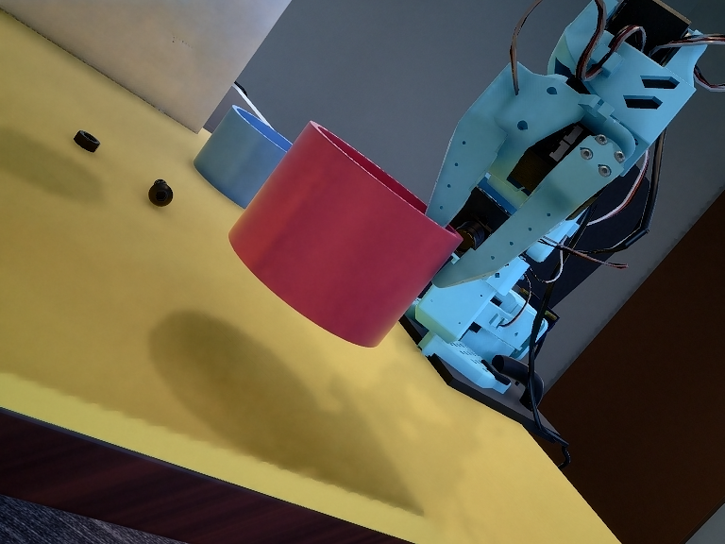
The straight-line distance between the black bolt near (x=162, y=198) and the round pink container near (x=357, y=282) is 19.0 centimetres.
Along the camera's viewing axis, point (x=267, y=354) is 34.6 centimetres out.
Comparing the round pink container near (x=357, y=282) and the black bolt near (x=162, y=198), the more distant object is the black bolt.
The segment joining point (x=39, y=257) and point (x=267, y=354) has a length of 11.3 centimetres.
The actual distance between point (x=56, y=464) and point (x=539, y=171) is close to 21.7 centimetres.
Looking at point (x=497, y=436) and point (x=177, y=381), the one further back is point (x=497, y=436).
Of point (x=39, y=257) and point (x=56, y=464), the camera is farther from point (x=39, y=257).
